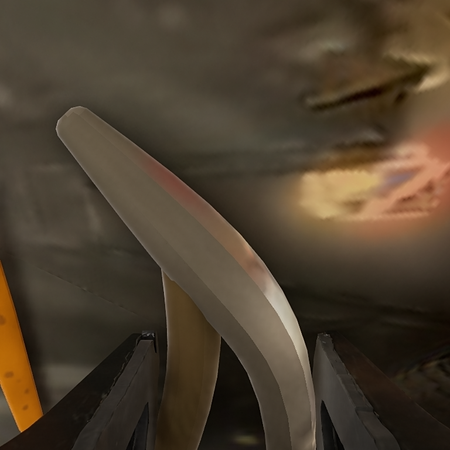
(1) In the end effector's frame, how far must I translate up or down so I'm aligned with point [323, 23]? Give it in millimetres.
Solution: 63 millimetres up
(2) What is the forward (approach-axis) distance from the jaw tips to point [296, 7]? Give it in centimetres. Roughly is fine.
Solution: 1 centimetre
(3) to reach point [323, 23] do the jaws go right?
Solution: yes
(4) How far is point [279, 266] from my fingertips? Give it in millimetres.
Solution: 21 millimetres
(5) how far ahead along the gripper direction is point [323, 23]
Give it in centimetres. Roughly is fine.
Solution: 1 centimetre
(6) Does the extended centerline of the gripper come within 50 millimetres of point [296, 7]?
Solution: no
